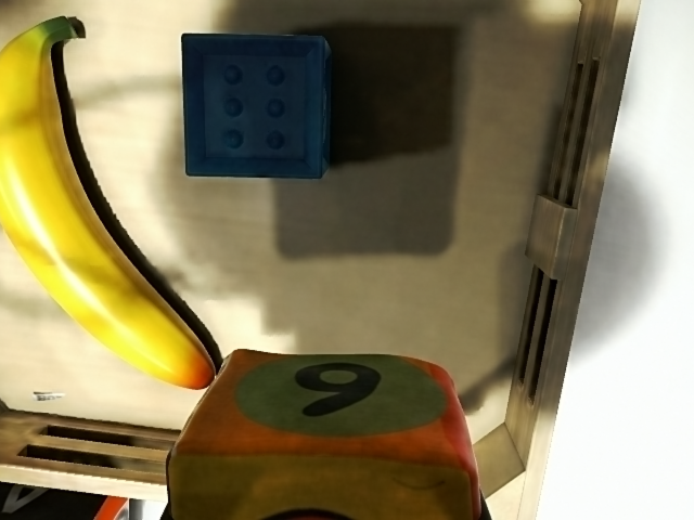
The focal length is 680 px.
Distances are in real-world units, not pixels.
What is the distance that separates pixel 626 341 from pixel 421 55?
173mm

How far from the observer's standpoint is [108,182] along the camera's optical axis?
1.059 feet

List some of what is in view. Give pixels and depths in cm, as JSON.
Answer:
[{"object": "blue cube", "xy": [280, 88], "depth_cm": 26.2}, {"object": "yellow banana", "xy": [114, 308], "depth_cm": 30.1}]

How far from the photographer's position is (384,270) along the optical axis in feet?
1.074

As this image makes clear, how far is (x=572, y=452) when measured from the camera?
35.0cm

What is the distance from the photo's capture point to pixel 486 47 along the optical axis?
0.304 metres

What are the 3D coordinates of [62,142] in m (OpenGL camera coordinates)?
(-0.127, 0.053, -0.303)

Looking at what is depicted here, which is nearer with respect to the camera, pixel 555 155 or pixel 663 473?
pixel 555 155

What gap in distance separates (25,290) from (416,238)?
19.5 centimetres

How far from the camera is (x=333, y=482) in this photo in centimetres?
15.6

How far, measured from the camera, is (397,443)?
16.2 cm

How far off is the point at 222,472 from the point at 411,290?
18.6 cm

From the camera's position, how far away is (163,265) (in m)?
0.330

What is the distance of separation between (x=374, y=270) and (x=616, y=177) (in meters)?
0.123

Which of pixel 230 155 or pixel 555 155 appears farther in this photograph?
pixel 555 155

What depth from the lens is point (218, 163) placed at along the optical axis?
0.880ft

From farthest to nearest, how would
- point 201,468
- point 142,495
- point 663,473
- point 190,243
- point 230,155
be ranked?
point 663,473 > point 190,243 > point 142,495 > point 230,155 > point 201,468

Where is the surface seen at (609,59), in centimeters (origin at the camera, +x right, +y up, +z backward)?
(10.0, 7.7, -25.7)
